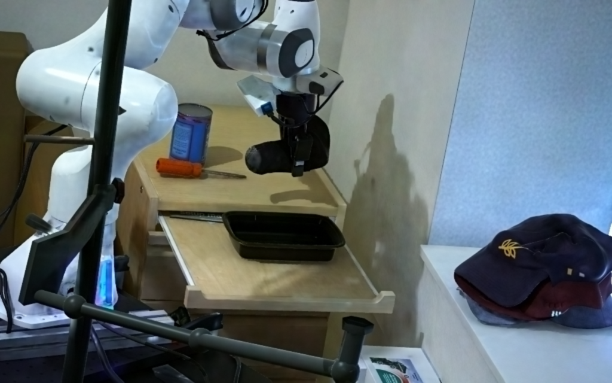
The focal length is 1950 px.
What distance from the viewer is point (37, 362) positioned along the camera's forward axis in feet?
9.739

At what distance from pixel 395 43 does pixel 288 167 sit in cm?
34.8

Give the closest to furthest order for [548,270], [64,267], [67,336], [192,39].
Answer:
[64,267]
[67,336]
[548,270]
[192,39]

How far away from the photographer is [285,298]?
11.355ft

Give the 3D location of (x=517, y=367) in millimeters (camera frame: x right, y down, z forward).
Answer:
(344, 286, 3173)

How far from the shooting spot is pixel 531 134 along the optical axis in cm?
355.2

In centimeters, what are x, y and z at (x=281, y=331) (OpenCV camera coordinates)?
(-4.8, 27.7, 386.7)

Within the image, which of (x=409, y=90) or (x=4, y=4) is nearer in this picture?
(x=409, y=90)

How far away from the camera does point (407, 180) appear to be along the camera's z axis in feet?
12.254

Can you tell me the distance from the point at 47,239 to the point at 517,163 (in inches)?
46.88

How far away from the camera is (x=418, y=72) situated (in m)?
3.712

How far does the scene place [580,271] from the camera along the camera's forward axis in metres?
3.310

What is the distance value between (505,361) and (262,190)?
0.815 meters

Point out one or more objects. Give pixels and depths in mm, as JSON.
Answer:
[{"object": "dark blue cap", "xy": [499, 275], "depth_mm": 3329}, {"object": "orange screwdriver", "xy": [178, 167], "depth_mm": 3806}, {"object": "sliding tray", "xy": [313, 291], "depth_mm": 3519}, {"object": "black tray", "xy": [244, 230], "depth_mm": 3696}, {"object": "black sock", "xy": [263, 158], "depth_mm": 3716}]

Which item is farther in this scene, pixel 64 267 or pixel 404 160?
pixel 404 160

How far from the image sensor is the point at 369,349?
3536 millimetres

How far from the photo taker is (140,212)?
377.6 centimetres

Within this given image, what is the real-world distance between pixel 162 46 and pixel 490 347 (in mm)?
742
